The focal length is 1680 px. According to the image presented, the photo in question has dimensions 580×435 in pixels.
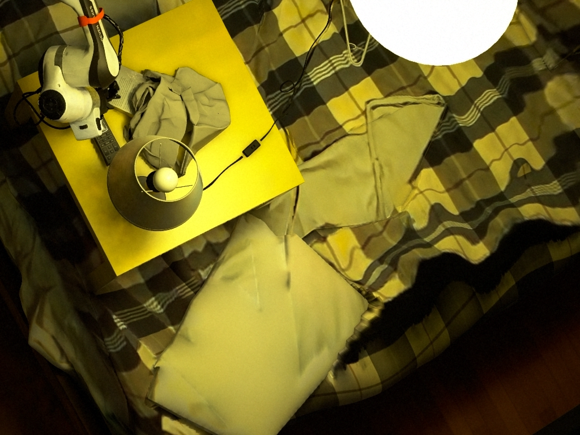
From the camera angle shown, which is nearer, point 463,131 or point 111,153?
point 111,153

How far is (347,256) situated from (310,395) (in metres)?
0.409

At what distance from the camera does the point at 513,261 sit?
483.2 cm

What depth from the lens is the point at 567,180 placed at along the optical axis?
4.932 m

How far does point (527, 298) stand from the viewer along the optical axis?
5.580 m

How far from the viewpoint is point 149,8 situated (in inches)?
184.97

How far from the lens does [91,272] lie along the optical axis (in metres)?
4.486

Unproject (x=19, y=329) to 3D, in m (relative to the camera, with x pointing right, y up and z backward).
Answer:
(-0.832, -0.344, -5.169)

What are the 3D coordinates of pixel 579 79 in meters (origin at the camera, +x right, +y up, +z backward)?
(0.862, 0.412, -4.996)

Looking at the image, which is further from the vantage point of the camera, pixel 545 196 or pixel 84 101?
pixel 545 196

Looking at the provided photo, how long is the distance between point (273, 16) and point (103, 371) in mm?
1121

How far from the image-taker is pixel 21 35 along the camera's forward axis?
459.0cm

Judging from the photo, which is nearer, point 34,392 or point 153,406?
point 153,406

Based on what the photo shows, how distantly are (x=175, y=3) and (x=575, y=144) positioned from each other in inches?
48.88

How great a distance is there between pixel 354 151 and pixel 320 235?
0.871ft

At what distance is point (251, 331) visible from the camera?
14.910 feet

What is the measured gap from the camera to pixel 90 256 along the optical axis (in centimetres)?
461.7
